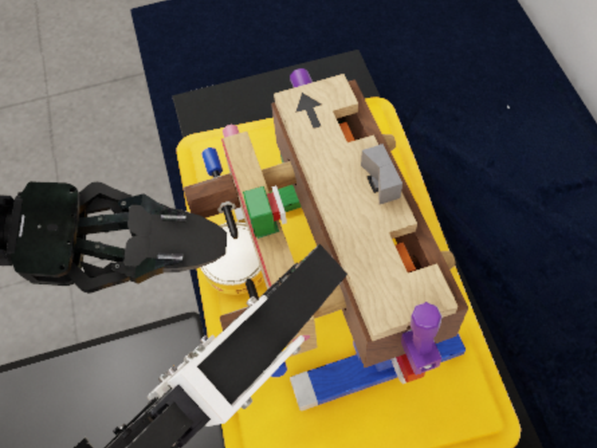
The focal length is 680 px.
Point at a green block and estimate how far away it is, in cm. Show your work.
Position in the image: (263, 224)
Endpoints: (258, 186), (272, 232)
Apparent span = √((272 − 258)² + (232 − 186)²) = 48 px
Real span ≈ 4.2 cm
Depth = focal length × real span / apparent span = 680 × 4.2 / 48 = 59.5 cm
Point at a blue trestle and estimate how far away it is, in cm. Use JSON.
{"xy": [338, 384], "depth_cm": 65.7}
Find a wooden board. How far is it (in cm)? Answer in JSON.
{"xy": [332, 187], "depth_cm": 59.7}
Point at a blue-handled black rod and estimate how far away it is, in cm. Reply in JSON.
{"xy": [212, 157], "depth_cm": 67.5}
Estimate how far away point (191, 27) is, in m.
1.103
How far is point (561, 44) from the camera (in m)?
1.069
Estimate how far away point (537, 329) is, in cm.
81.4
